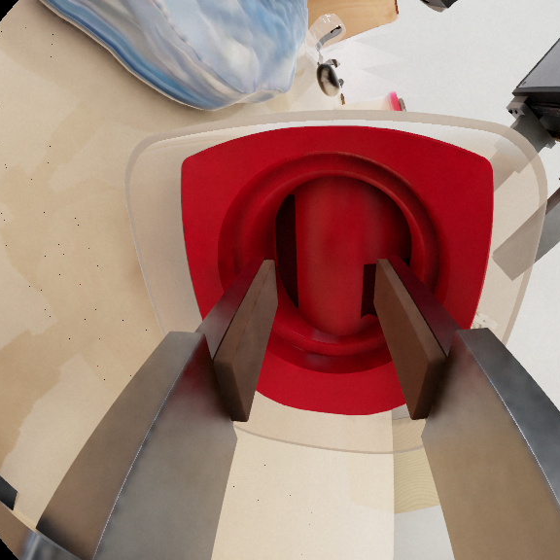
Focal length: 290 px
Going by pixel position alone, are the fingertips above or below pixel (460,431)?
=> above
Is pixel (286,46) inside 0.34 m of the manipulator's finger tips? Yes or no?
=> yes
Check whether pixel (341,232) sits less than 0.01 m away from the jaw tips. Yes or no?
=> no
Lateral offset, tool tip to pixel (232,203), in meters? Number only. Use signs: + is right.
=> -0.029
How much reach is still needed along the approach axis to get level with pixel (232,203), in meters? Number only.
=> 0.011
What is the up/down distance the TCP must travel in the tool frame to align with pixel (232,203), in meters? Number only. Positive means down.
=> -0.023
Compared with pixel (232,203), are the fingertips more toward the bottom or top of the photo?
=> bottom
